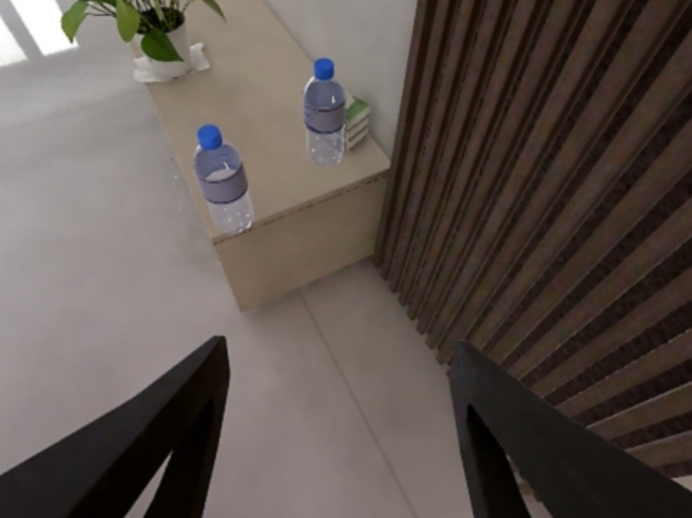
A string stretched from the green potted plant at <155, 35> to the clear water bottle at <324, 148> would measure 35.2 cm.
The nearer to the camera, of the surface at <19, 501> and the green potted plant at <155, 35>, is the surface at <19, 501>.
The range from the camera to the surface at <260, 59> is 93.8 cm.
